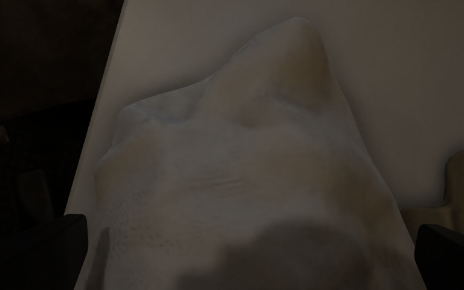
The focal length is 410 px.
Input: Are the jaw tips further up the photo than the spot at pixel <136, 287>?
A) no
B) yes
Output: B)
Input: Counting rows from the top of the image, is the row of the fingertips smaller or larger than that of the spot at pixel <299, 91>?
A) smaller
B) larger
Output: B)
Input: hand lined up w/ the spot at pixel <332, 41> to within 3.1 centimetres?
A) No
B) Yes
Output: A)
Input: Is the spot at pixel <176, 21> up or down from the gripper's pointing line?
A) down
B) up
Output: B)
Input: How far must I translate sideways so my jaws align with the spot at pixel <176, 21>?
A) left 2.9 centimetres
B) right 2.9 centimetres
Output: A)
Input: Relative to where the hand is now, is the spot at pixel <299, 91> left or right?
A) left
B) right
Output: B)
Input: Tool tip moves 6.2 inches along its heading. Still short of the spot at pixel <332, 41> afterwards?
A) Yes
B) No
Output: B)
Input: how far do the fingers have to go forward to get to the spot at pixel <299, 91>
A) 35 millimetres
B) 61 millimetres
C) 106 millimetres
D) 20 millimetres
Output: A)
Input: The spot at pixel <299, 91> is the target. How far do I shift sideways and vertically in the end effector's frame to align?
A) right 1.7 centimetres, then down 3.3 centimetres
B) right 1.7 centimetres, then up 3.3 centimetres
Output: B)
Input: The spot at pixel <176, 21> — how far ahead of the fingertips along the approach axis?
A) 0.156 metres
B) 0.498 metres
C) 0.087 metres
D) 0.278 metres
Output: C)
